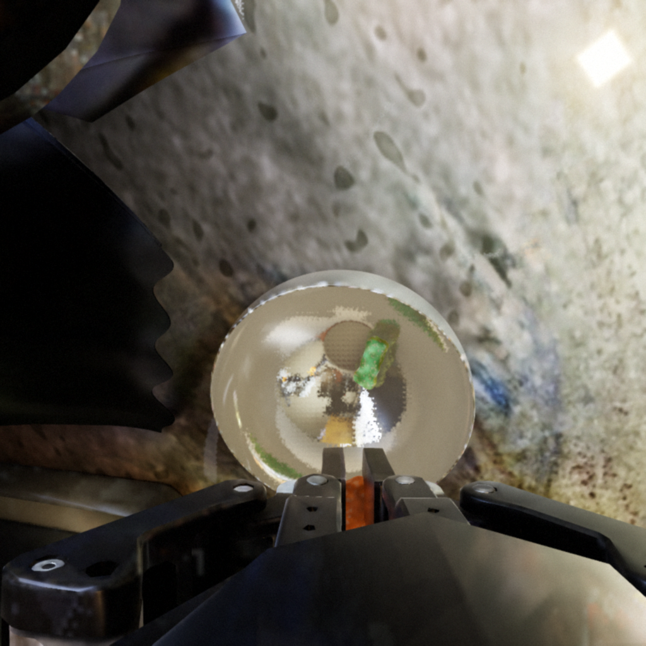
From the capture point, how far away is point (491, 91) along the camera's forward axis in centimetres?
24.0

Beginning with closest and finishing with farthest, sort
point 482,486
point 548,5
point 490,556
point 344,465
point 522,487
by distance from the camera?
point 490,556 < point 482,486 < point 344,465 < point 548,5 < point 522,487

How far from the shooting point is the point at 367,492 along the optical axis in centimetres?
16.2

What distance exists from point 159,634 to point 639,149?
0.864 feet

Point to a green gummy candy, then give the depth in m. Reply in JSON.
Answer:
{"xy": [373, 359], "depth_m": 0.290}

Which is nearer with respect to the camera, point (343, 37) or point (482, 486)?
point (482, 486)

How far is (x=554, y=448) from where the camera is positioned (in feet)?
1.01

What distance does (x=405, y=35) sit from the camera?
23.6 cm

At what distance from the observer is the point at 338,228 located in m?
0.28

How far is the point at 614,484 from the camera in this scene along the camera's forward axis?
0.31 meters

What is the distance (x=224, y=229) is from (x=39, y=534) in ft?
0.77

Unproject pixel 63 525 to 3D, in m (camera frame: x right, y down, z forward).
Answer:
(-0.169, 0.132, 0.350)

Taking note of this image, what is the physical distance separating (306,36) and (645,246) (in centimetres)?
18.7

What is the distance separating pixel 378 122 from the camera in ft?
0.83

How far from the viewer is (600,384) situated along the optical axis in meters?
0.29

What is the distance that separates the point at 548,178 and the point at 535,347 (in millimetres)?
88

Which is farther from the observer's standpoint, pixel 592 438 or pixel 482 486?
pixel 592 438

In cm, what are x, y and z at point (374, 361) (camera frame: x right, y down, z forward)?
(2.8, 2.1, 29.0)
